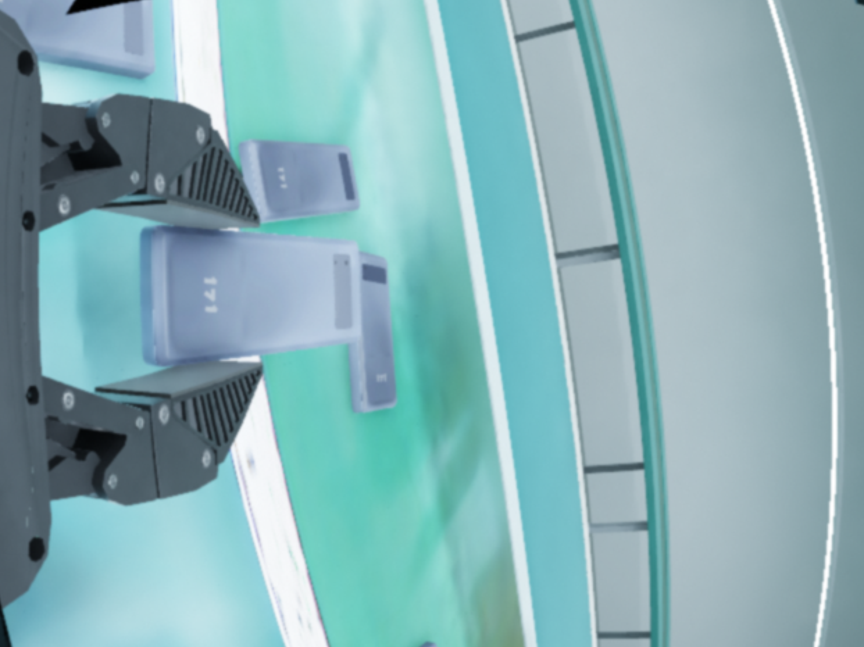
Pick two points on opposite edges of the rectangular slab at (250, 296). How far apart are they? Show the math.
Physical span ≈ 4.7 cm
Opposite edges: (250, 232), (250, 356)
Span in pixels = 356 - 232 = 124 px
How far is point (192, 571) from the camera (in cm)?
23.5
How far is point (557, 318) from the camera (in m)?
0.985
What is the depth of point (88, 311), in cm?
21.7
